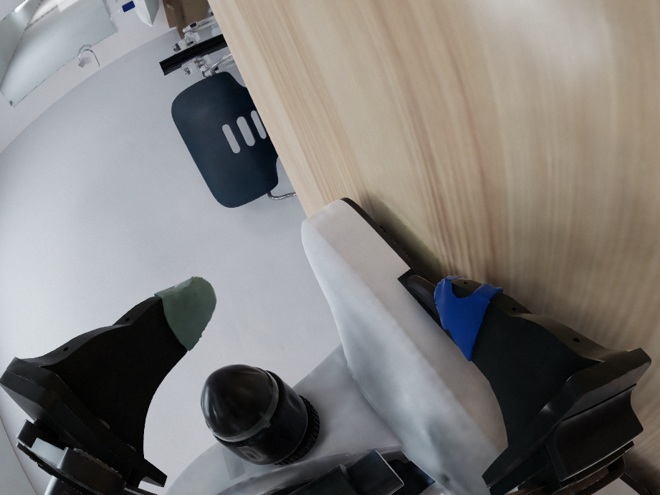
Q1. Is the chair at <198, 118> located more distant from the camera compared to the point at <426, 142>? Write 1 for yes and 0 for no.
A1. 1

Q2. Depth difference? the point at <324, 468> vs. the point at <477, 482>. Use meters. Roughly is fine.
A2. Roughly 0.05 meters.

Q3. Tell me if the point at <383, 220> is beyond 0.099 meters from the camera. Write 1 for yes and 0 for no.
A3. 1

